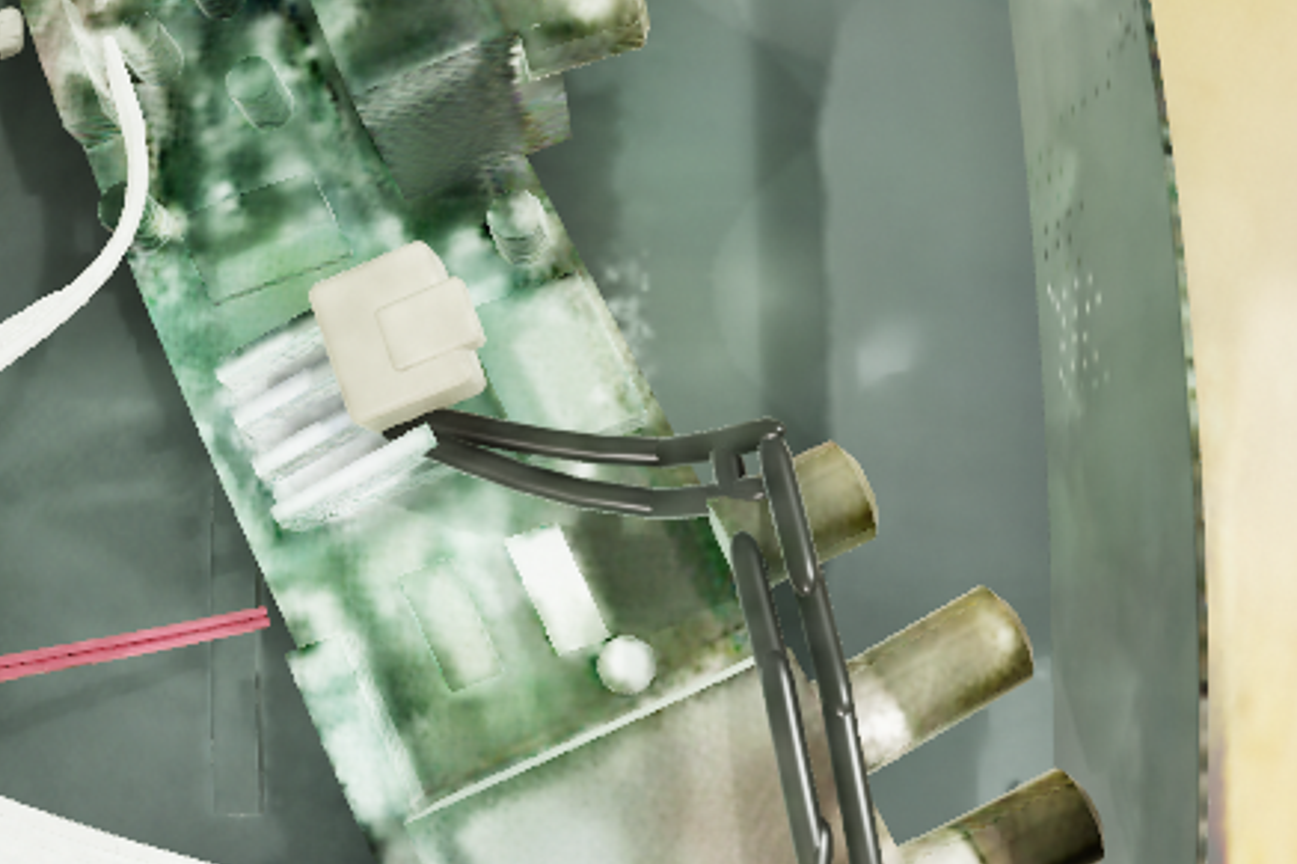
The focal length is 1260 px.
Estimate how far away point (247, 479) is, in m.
0.12
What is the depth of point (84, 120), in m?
0.11
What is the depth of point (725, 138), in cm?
12.4
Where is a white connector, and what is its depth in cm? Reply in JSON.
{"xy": [431, 322], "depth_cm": 10.3}
